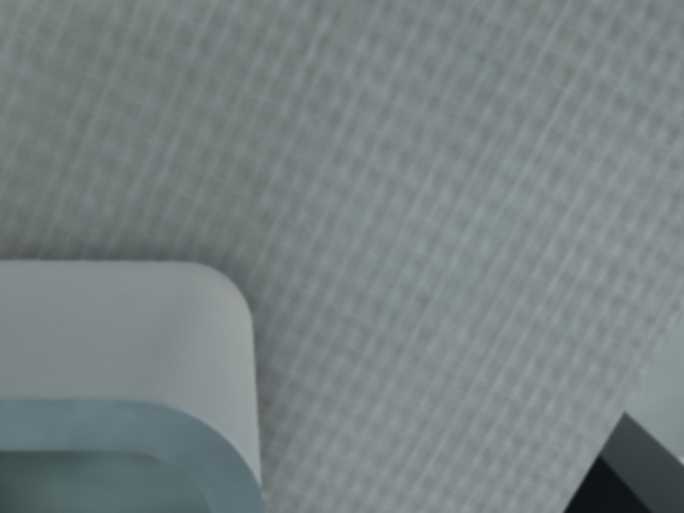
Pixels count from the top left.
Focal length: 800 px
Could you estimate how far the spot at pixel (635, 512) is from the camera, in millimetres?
464 millimetres
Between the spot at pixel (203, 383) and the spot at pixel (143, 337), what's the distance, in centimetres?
3.1 centimetres
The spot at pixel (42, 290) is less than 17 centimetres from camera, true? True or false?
false
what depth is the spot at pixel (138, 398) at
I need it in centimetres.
16.2 centimetres
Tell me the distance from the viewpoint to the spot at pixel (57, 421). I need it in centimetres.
16.0 centimetres
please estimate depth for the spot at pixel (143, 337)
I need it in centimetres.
20.8 centimetres
